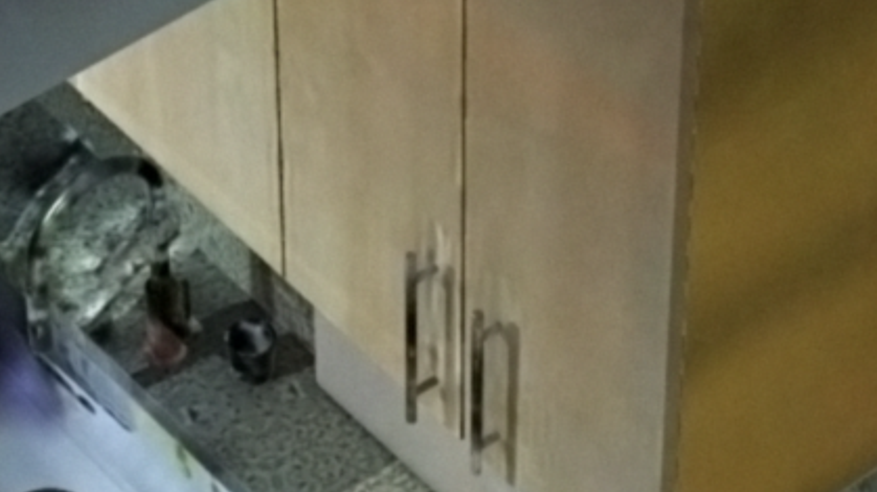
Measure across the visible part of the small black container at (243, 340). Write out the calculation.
Actual span ~ 7.5 cm
Edge pixels: (250, 318), (250, 385)
Span in pixels = 385 - 318 = 67 px
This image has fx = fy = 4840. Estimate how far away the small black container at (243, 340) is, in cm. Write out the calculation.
Depth = focal length * actual span / span in pixels = 4840 * 7.5 / 67 = 541.8 cm
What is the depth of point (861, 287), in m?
4.368
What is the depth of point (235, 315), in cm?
554.0
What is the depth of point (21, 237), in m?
5.628
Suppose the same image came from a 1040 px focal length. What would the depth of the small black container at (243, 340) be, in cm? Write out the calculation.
Depth = focal length * actual span / span in pixels = 1040 * 7.5 / 67 = 116.4 cm
